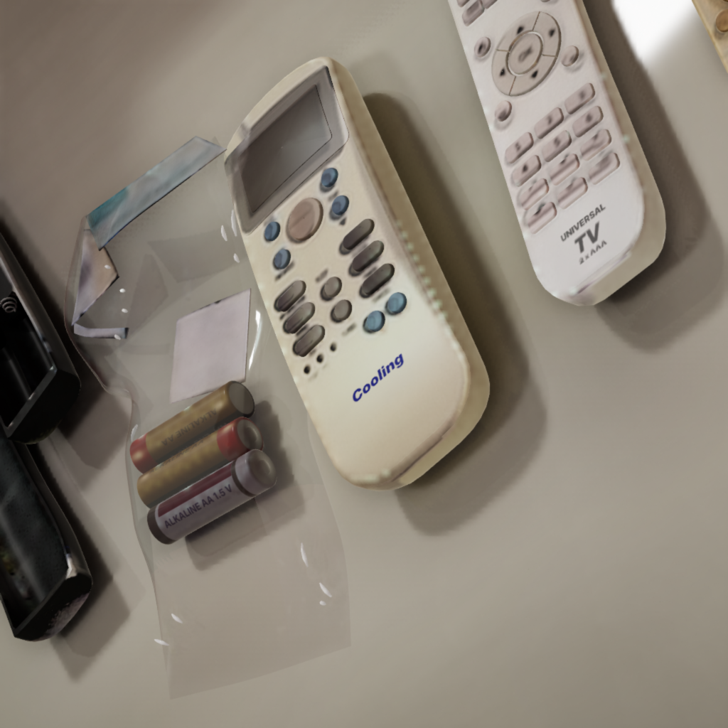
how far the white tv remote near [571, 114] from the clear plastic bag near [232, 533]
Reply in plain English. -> Looks like 18.2 cm.
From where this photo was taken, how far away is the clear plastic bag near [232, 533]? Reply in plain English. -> Around 93.7 cm.
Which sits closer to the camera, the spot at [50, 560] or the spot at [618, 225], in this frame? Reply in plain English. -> The spot at [618, 225] is in front.
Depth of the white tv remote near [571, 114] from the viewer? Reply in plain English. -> Around 87.3 cm.
